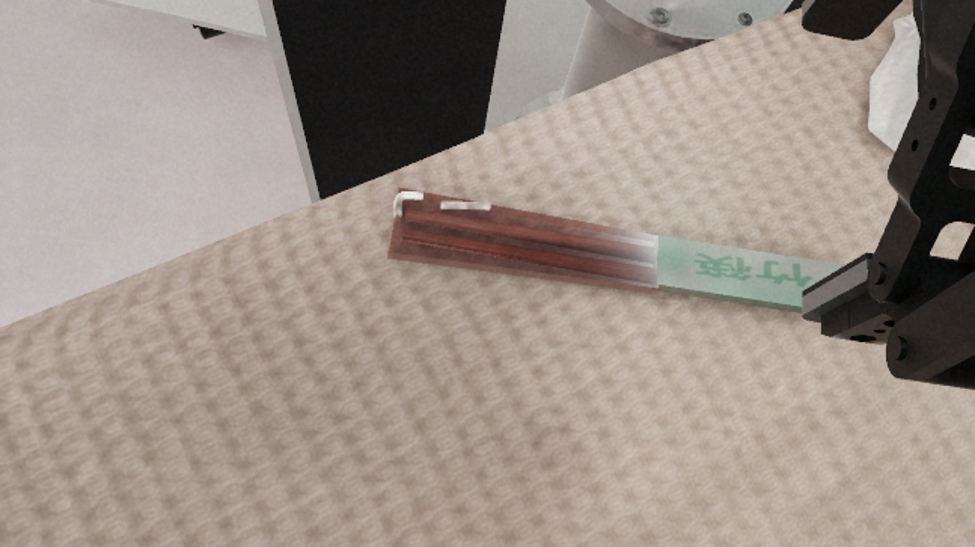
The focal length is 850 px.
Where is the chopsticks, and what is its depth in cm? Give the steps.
Pixel: (457, 238)
Opposite edges: (609, 287), (619, 229)
Size in pixels = √((619 − 609)² + (287 − 229)²) = 59 px
Real size ≈ 2.4 cm
Depth = focal length × real size / size in pixels = 850 × 2.4 / 59 = 34.6 cm
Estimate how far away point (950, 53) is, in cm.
15.9
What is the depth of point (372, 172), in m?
0.69
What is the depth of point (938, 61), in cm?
16.4
